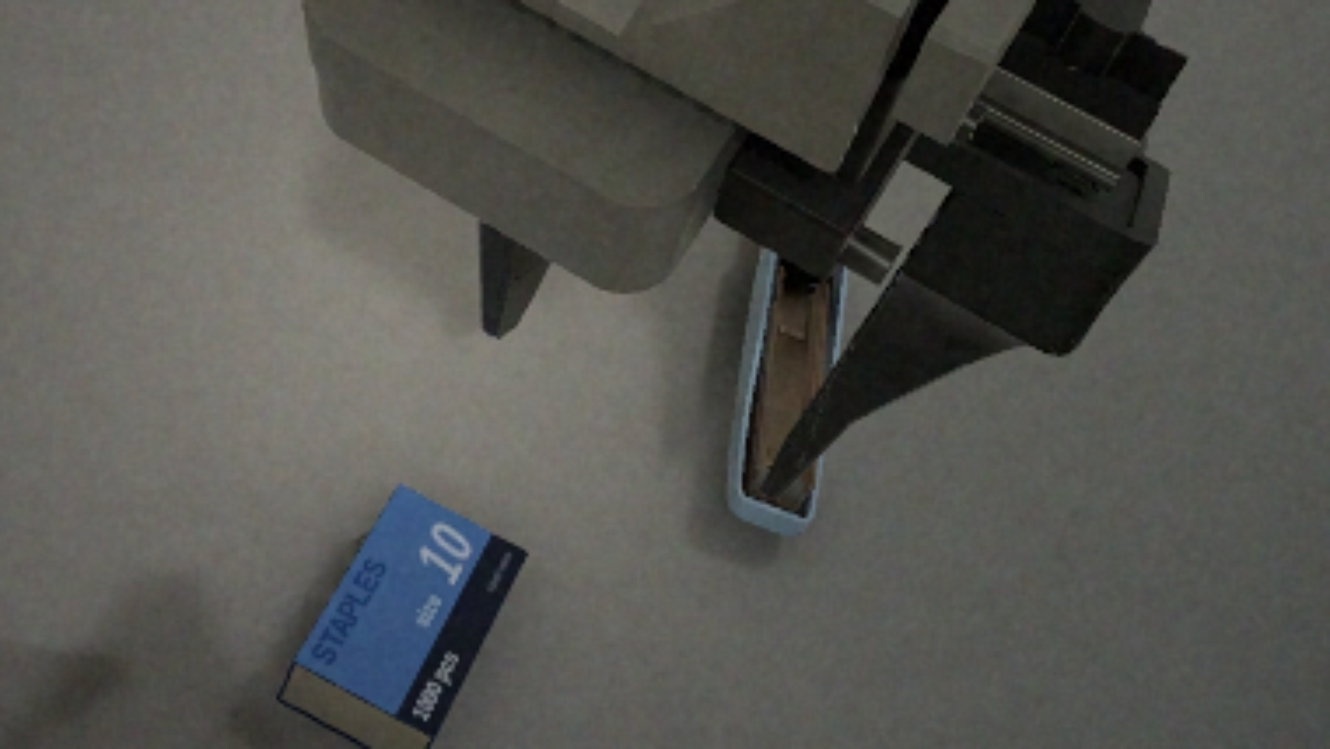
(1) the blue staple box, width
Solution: roughly 1.1 inches
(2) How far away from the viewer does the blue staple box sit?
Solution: roughly 15.2 inches
